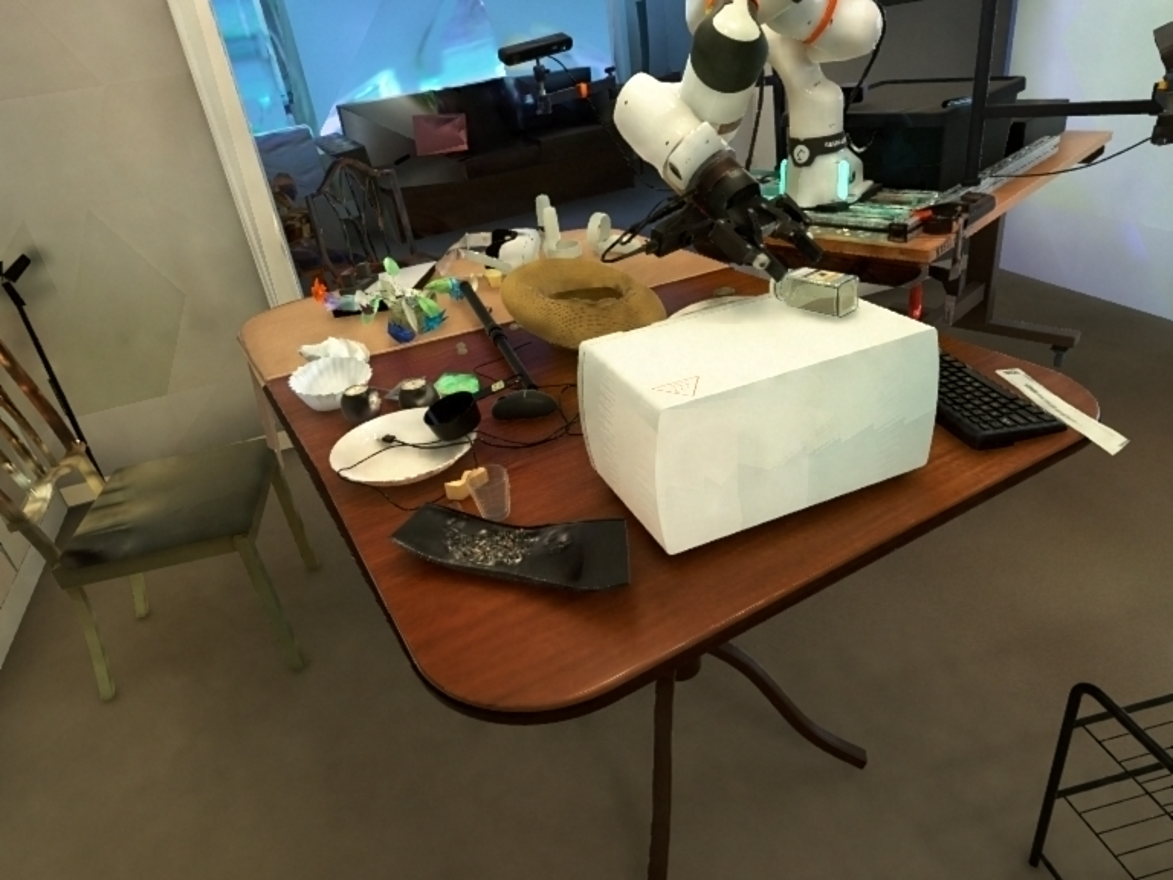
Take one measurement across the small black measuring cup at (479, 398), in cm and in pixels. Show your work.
Physical size ≈ 15.6 cm
Edges: (432, 431), (519, 372)
Size in the image = √((519 − 432)² + (431 − 372)²) = 105 px
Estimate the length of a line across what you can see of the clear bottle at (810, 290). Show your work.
Physical size ≈ 11.0 cm
Edges: (769, 284), (858, 298)
Size in the image = √((858 − 769)² + (298 − 284)²) = 90 px
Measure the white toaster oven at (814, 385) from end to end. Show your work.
Physical size ≈ 42.5 cm
Edges: (590, 461), (937, 344)
Size in the image = √((937 − 590)² + (461 − 344)²) = 366 px
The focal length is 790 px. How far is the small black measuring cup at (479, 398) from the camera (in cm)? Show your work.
Distance = focal length × physical size / size in the image = 790 × 15.6 / 105 = 117.4 cm
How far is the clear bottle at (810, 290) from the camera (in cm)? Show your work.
Distance = focal length × physical size / size in the image = 790 × 11.0 / 90 = 96.6 cm
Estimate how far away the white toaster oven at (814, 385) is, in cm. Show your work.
Distance = focal length × physical size / size in the image = 790 × 42.5 / 366 = 91.7 cm
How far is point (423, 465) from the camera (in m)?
1.16
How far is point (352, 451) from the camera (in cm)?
120.2
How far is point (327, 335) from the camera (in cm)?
172.7
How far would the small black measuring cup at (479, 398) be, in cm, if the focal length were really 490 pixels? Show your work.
Distance = focal length × physical size / size in the image = 490 × 15.6 / 105 = 72.8 cm
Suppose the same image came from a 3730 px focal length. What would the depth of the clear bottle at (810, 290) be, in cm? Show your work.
Distance = focal length × physical size / size in the image = 3730 × 11.0 / 90 = 455.9 cm
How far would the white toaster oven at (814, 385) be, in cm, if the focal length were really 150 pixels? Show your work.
Distance = focal length × physical size / size in the image = 150 × 42.5 / 366 = 17.4 cm
